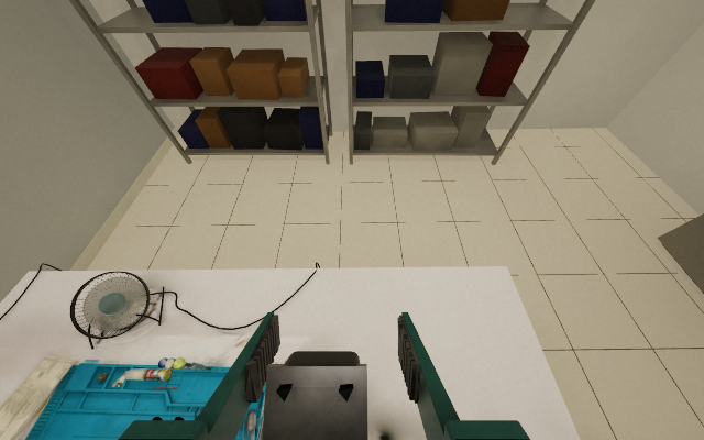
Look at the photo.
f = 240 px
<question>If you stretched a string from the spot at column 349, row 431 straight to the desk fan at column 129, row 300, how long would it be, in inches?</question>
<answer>29.9 inches</answer>
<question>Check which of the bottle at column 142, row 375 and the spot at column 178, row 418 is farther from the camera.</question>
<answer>the bottle at column 142, row 375</answer>
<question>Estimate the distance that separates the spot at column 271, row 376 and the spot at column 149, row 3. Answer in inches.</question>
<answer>79.3 inches</answer>
